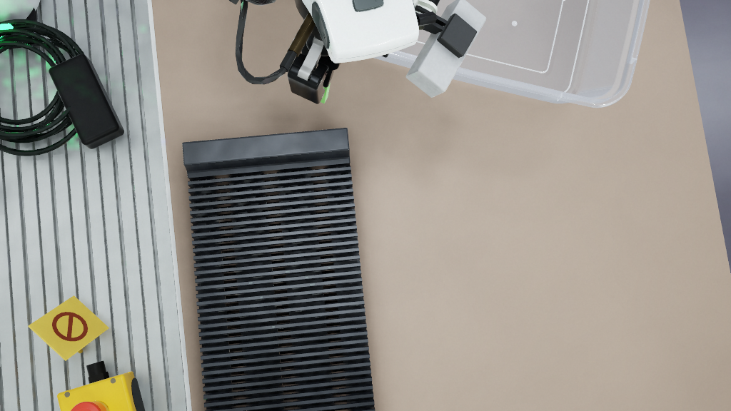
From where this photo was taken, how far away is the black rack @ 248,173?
~86.6 cm
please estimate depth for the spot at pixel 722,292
~89.0 cm
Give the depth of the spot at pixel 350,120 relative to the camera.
~90.1 cm
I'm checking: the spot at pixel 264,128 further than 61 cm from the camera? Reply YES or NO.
YES
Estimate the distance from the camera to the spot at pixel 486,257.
~88.6 cm
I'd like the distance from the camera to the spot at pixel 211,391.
~84.4 cm
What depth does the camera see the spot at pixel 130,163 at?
~102.0 cm
